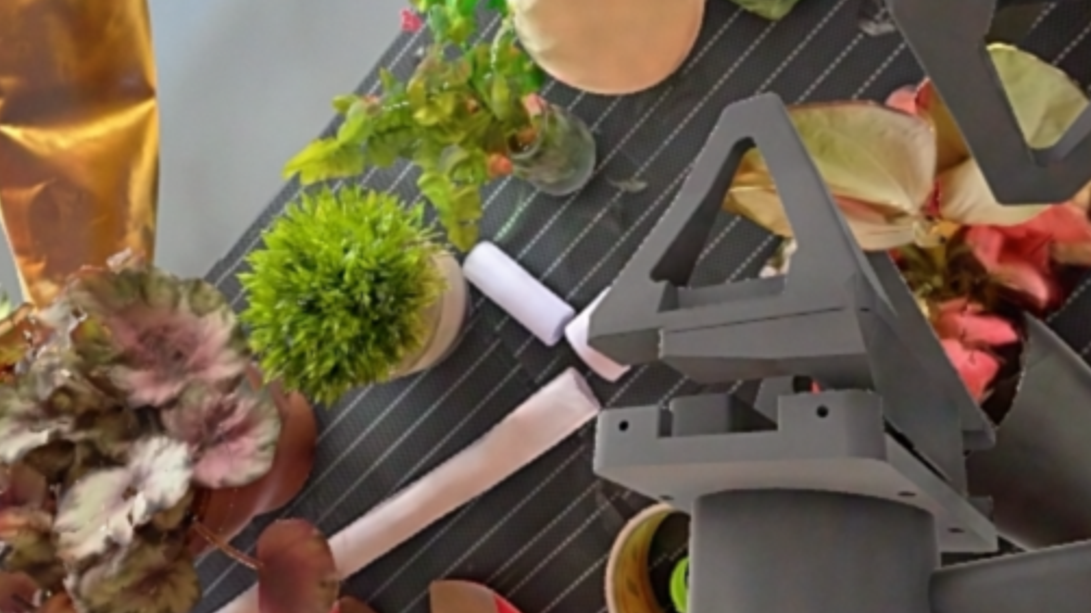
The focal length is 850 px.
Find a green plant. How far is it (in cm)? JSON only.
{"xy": [414, 290], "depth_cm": 44.6}
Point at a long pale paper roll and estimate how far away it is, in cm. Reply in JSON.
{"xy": [414, 514], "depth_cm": 49.7}
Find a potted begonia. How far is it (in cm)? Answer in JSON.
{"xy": [122, 505], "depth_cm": 39.0}
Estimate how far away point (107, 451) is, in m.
0.42
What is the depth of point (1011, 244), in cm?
35.4
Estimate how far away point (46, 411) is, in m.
0.42
